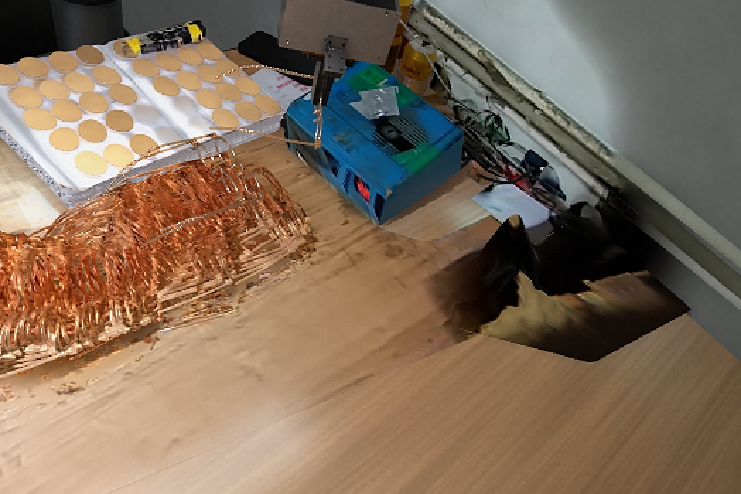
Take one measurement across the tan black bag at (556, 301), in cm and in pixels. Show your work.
Physical size ≈ 26.9 cm
Endpoints: (487, 241), (613, 351)
Apparent size = √((613 - 487)² + (351 - 241)²) = 167 px
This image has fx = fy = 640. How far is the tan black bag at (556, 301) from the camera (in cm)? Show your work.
Depth = focal length × physical size / apparent size = 640 × 26.9 / 167 = 103.1 cm
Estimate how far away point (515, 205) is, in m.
1.191
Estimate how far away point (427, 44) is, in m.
1.275
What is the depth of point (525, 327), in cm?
100.7
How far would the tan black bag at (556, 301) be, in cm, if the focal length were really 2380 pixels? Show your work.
Depth = focal length × physical size / apparent size = 2380 × 26.9 / 167 = 383.4 cm
